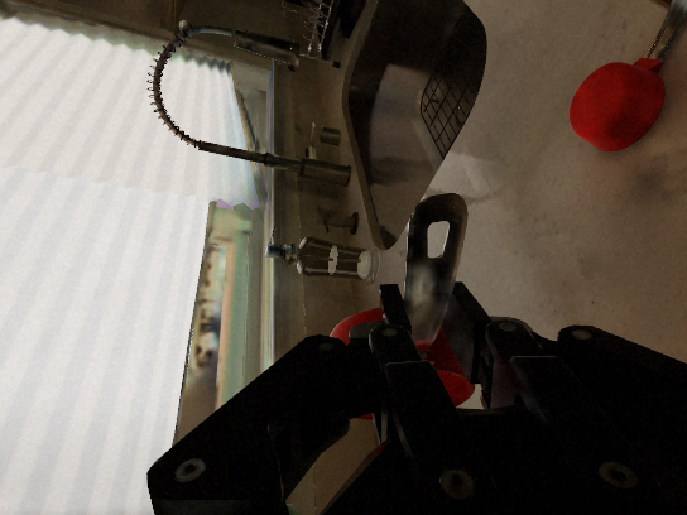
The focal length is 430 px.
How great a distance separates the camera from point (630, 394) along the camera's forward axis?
0.11 meters

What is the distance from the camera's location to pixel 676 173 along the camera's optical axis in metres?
0.29

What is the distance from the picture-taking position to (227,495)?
0.239ft

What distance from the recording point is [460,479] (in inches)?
2.67

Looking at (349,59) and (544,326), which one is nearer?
(544,326)

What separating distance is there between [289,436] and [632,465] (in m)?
0.07

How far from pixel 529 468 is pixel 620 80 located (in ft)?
1.05

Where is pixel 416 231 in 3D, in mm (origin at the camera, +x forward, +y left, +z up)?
(135, -23, 8)

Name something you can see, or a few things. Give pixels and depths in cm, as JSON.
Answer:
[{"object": "red measuring cup", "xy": [596, 105], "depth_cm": 31.8}, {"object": "soap dispenser", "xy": [331, 255], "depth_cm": 77.8}]

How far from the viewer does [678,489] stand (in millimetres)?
74

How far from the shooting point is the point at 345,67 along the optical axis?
46.88 inches

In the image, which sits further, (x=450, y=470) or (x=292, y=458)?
(x=292, y=458)

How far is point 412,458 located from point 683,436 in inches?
2.96

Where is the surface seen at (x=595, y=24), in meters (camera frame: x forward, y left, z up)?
(0.372, -0.220, 0.203)

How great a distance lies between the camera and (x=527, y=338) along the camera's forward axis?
11.6 cm

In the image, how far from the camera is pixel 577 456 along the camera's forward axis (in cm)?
7.1

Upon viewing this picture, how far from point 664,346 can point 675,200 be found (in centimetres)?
9.8

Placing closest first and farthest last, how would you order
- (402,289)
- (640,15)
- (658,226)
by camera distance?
(658,226) < (640,15) < (402,289)
